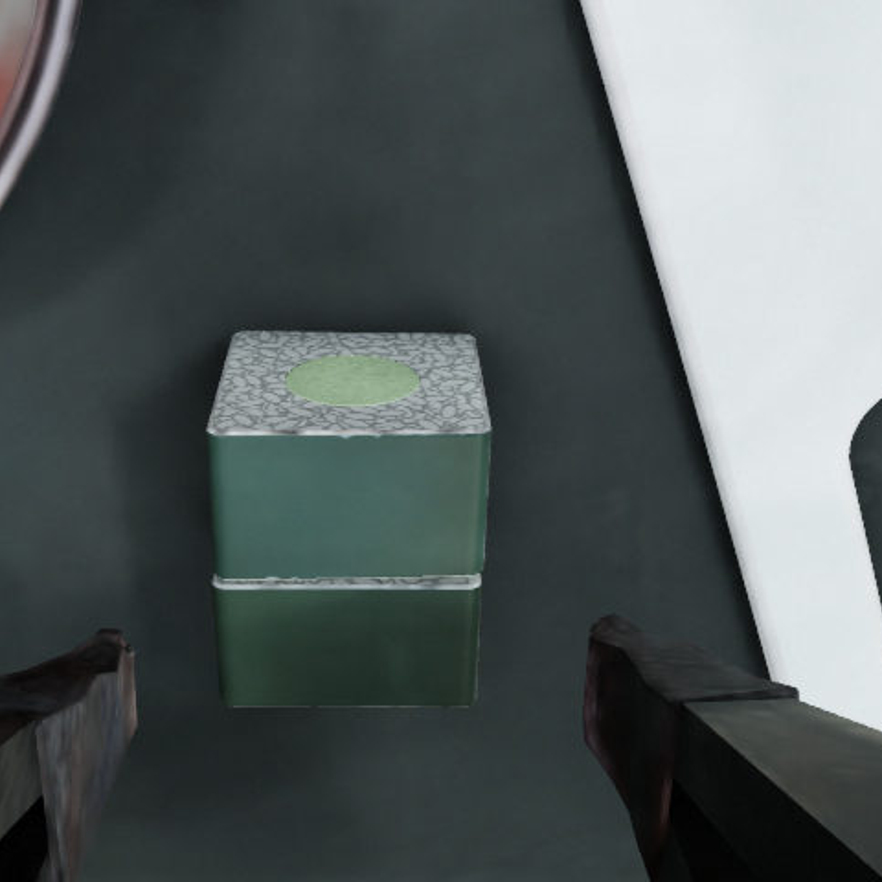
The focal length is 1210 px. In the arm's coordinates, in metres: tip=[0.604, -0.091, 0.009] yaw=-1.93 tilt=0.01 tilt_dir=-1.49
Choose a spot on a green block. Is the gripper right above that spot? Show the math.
Green block: at (386, 462)
Going straight down, the gripper lands at: (362, 578)
Gap right in the picture ≈ 0.003 m
Gap up in the picture ≈ 0.017 m
Picture right, in the arm's axes = (cos(yaw), sin(yaw)) = (cos(-1.93), sin(-1.93)) = (-0.352, -0.936)
Picture up, in the arm's axes = (-sin(yaw), cos(yaw)) = (0.936, -0.352)
Move = gap right × picture right + gap up × picture up = 0.003 × (-0.352, -0.936) + 0.017 × (0.936, -0.352) = (0.015, -0.009) m
New position = tip + move = (0.604, -0.091) + (0.015, -0.009) = (0.619, -0.100) m
Length of the move = √(0.015² + (-0.009)²) = 0.017 m
Lined up (within 0.02 m)? 0.017 < 0.02, so yes
